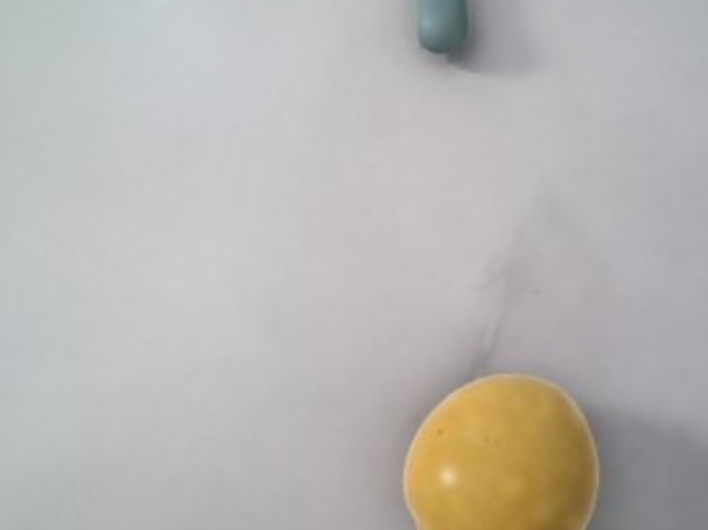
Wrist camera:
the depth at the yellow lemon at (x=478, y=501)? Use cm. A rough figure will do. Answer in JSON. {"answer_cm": 11}
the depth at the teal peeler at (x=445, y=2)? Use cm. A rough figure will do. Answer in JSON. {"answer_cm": 21}
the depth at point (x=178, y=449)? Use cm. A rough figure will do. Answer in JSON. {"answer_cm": 18}
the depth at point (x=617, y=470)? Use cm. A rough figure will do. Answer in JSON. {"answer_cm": 16}
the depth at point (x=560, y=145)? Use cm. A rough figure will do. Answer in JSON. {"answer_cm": 21}
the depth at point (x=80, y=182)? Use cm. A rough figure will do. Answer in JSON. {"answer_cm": 22}
